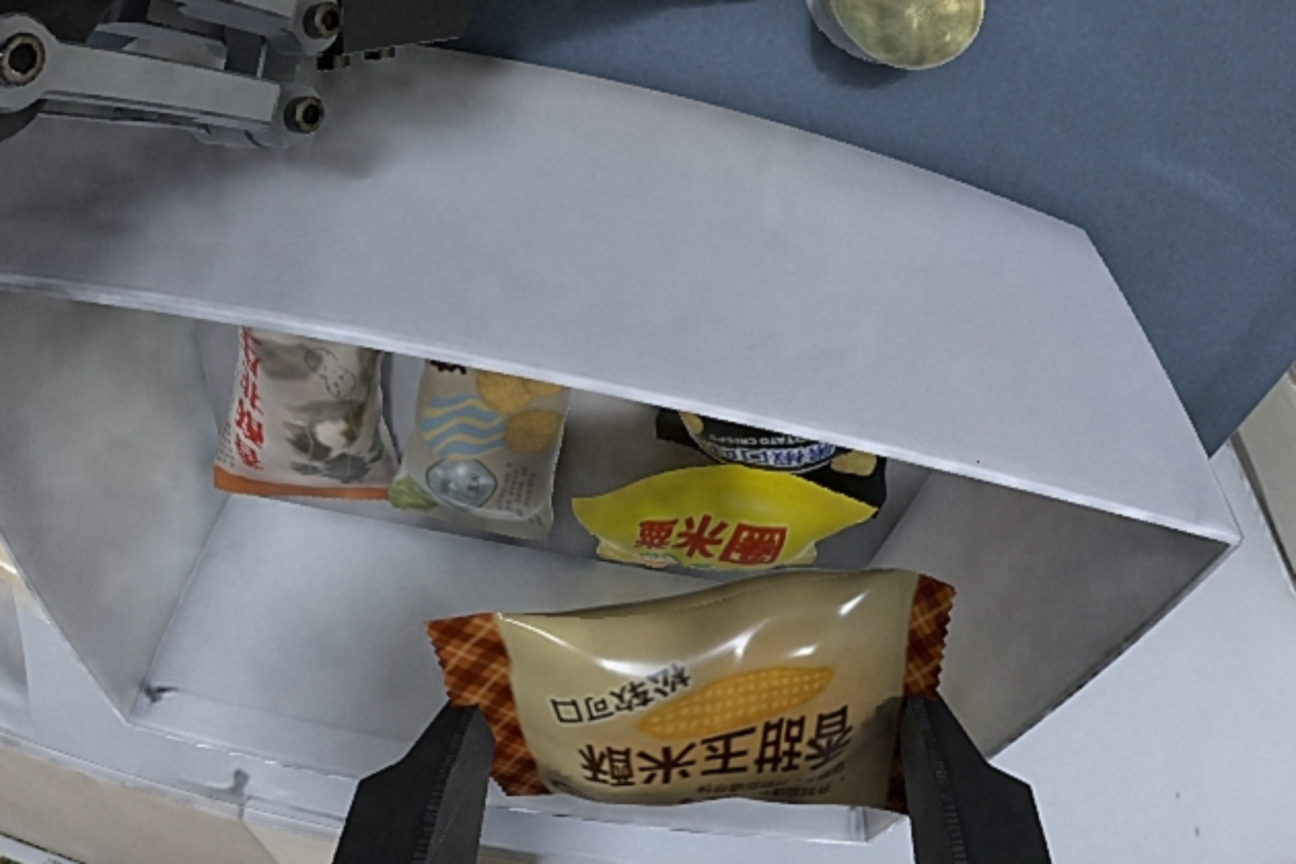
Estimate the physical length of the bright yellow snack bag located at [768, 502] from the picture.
about 9.3 centimetres
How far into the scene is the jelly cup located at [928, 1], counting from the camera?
about 15.1 centimetres
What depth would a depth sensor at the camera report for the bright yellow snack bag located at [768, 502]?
about 26.8 centimetres
